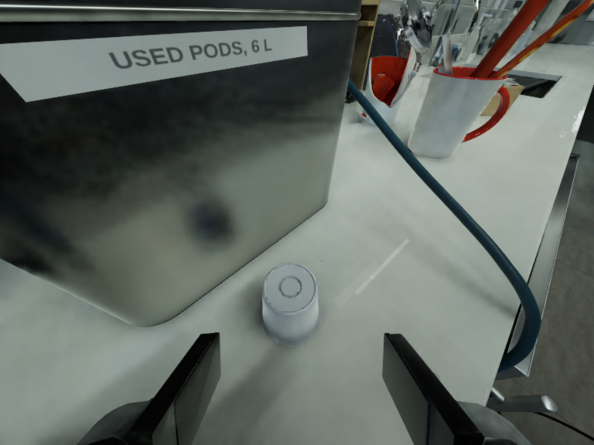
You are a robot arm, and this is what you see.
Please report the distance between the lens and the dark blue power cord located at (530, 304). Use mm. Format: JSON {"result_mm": 150}
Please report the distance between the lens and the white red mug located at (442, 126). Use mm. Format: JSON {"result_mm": 296}
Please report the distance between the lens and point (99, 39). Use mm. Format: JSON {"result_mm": 60}
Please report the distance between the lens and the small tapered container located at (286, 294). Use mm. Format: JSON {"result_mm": 126}
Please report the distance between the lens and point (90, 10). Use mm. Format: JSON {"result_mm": 56}
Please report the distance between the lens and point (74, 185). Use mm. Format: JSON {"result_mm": 74}
